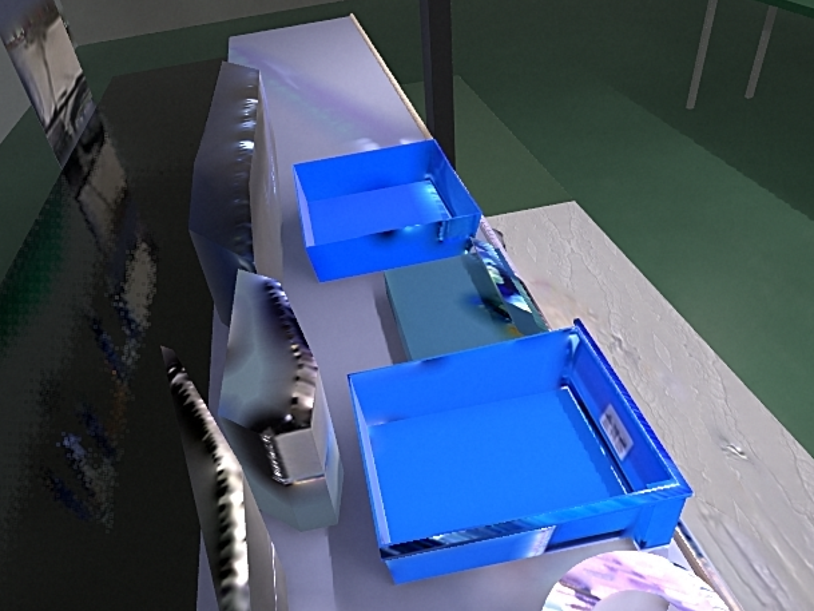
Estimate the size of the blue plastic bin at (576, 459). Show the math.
Actual size ≈ 25.5 cm
Edges: (366, 481), (652, 427)
Size in the image = √((652 − 366)² + (481 − 427)²) = 291 px
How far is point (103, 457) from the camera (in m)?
1.25
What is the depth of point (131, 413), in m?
1.34
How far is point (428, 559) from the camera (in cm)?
50.9
